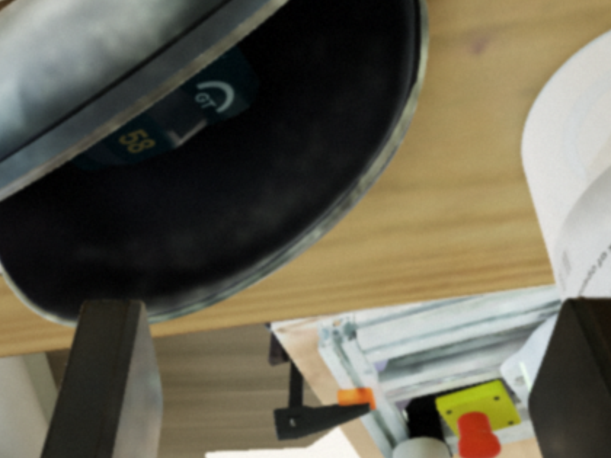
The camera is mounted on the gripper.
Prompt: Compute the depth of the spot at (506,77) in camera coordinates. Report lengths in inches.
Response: 9.2 inches

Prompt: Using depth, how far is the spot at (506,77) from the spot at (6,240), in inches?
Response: 7.0 inches

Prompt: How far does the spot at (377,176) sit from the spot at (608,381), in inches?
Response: 4.8 inches

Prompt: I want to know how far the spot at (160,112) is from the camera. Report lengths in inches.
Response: 8.1 inches

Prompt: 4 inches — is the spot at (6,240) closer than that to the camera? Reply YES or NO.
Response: NO

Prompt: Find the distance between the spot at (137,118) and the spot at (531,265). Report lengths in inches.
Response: 6.8 inches

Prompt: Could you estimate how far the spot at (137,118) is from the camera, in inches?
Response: 8.1 inches

